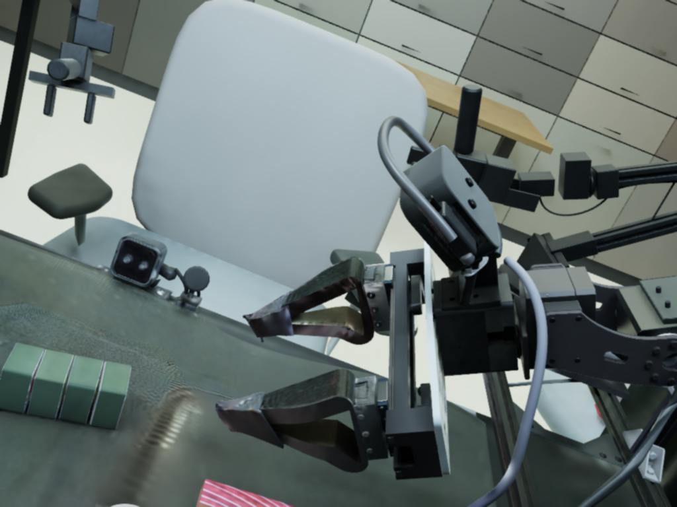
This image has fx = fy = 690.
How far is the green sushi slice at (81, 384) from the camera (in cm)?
52.3
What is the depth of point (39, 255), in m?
0.711
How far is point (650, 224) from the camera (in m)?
0.864
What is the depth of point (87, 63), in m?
0.848
